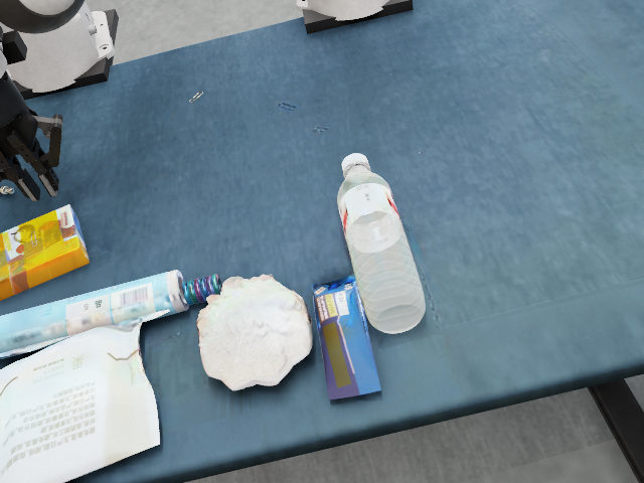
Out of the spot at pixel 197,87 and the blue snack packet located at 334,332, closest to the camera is the blue snack packet located at 334,332.
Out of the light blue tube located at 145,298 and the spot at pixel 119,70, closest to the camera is the light blue tube located at 145,298.
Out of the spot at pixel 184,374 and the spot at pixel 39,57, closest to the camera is the spot at pixel 184,374.
